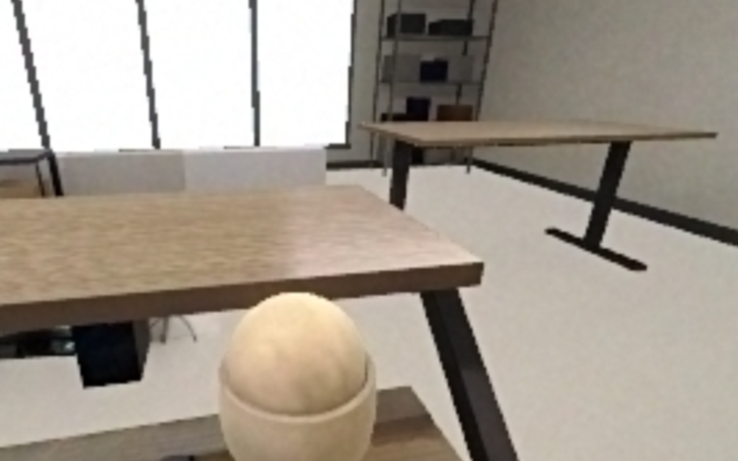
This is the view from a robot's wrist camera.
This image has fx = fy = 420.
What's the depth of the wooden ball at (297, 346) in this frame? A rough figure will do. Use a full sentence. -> Looking through the camera, the wooden ball at (297, 346) is about 11 centimeters away.
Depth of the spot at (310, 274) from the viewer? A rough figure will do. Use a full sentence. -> In this image, the depth of the spot at (310, 274) is roughly 22 centimeters.
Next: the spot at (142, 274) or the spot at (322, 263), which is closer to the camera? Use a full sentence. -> When the spot at (142, 274) and the spot at (322, 263) are compared by distance to the camera, the closer is the spot at (142, 274).
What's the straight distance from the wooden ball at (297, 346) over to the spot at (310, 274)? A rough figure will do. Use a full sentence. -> The Euclidean distance from the wooden ball at (297, 346) to the spot at (310, 274) measures 11 centimeters.
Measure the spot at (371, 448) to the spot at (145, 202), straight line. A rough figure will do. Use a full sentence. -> The spot at (371, 448) and the spot at (145, 202) sit about 25 centimeters from each other.
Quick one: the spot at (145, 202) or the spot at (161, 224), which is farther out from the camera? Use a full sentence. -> Checking the spot at (161, 224) against the spot at (145, 202), the farther from the camera turns out to be the spot at (145, 202).
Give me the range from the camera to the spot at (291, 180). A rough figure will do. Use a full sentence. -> Seen from the camera, the spot at (291, 180) lies at a depth of 180 centimeters.
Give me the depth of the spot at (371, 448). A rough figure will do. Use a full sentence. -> The spot at (371, 448) sits 28 centimeters from the camera.
